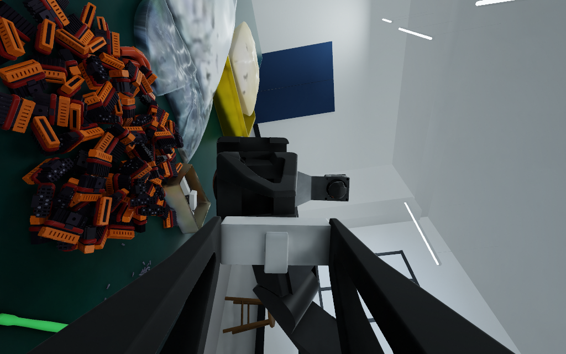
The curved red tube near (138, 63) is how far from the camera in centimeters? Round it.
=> 46 centimetres
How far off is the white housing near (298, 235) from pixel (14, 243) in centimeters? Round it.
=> 31 centimetres
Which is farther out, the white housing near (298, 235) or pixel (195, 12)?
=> pixel (195, 12)
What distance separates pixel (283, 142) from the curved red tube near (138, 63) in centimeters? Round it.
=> 40 centimetres
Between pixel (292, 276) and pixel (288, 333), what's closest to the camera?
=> pixel (292, 276)
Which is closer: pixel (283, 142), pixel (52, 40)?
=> pixel (283, 142)
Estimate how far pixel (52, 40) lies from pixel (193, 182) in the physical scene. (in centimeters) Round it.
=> 39 centimetres
